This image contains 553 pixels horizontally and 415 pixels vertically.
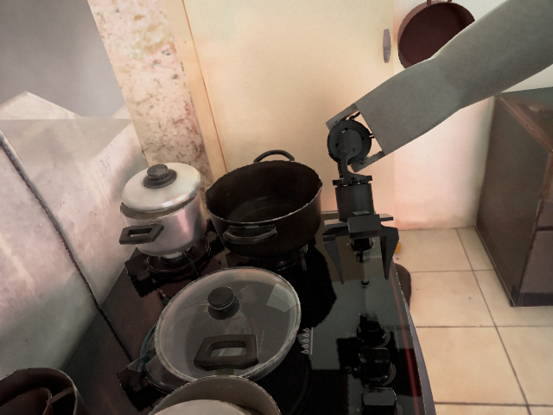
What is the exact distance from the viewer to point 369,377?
0.606m

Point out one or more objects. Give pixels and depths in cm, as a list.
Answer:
- black pot (242, 220): 91.6 cm
- silver pot lid (152, 182): 84.6 cm
- burner grate (132, 373): 64.7 cm

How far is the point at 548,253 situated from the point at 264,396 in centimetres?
152.1

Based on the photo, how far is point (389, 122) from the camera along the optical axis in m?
0.589

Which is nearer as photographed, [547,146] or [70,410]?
[70,410]

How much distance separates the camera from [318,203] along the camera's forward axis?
79.1cm

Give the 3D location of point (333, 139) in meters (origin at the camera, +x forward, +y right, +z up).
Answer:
(0.624, 0.085, 0.102)

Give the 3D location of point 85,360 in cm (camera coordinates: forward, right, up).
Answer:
(72.8, -33.6, -26.9)

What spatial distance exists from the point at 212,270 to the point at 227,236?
0.193m

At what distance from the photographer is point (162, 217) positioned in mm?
792

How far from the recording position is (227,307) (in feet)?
2.039

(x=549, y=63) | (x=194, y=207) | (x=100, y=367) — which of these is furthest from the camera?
(x=194, y=207)

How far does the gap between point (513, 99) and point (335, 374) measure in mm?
1591

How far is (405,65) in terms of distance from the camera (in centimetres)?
169.0

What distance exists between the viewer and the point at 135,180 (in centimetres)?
88.2

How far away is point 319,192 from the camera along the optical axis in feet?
2.567

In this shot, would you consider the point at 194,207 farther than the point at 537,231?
No

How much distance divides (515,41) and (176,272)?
715 millimetres
